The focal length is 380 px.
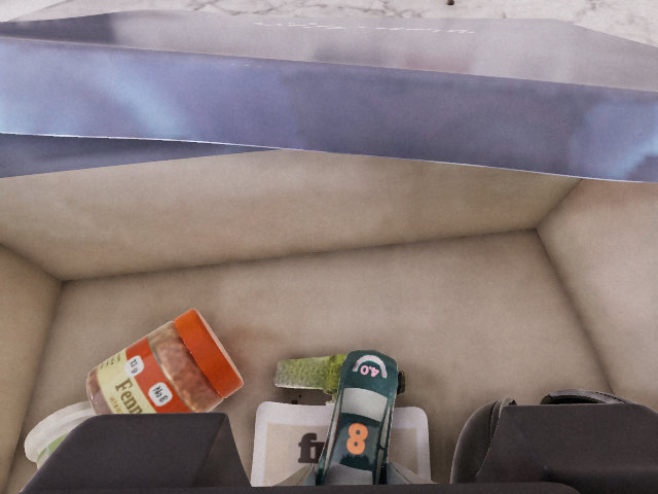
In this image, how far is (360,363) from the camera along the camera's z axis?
0.170 metres

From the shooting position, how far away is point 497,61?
131 mm

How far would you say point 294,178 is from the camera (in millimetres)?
174

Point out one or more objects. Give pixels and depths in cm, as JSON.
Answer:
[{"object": "small teal toy car", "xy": [365, 427], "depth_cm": 14.5}]

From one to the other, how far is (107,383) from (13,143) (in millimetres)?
97

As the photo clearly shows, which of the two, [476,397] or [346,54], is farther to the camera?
[476,397]

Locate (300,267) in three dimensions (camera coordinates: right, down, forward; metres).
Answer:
(-0.017, 0.012, 0.230)

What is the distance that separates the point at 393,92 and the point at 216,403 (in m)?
0.148

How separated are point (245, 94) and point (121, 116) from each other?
0.042 m

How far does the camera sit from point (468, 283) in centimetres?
22.5

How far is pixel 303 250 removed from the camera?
231 mm

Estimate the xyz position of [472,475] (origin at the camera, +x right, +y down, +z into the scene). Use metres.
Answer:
(0.053, 0.084, 0.139)

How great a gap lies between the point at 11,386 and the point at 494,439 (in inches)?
8.82

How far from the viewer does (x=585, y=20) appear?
0.374m

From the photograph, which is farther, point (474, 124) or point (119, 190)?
point (119, 190)

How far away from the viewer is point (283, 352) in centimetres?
20.4

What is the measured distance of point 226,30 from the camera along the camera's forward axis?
0.539 feet
